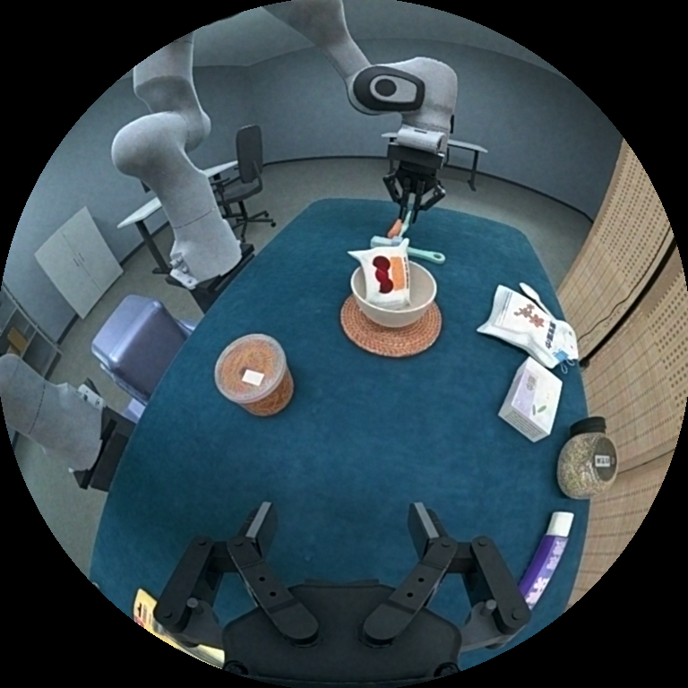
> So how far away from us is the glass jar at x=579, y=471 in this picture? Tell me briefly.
Approximately 15.1 cm.
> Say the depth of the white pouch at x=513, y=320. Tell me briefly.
Close to 32.1 cm.
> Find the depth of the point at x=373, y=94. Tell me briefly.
Approximately 21.3 cm.
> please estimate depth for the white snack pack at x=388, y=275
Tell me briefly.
Around 32.7 cm.
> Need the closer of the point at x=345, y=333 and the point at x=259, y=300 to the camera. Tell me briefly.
The point at x=345, y=333, it seems.
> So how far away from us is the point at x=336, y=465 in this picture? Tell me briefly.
Estimated at 25.0 cm.
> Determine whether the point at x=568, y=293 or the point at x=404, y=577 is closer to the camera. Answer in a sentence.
The point at x=404, y=577 is nearer the lens.
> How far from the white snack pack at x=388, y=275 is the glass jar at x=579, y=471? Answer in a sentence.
The distance is about 36.6 cm.
